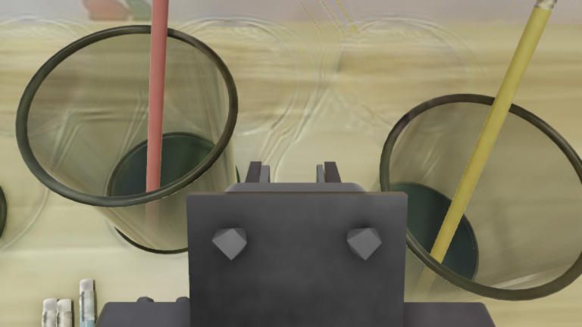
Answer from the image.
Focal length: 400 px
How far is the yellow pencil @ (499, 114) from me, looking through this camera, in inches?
7.0

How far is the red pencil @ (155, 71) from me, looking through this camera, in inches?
7.5

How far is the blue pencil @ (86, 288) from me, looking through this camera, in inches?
8.8

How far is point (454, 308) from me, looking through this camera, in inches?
3.1

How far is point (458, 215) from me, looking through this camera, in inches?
8.0

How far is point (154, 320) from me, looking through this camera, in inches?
3.0

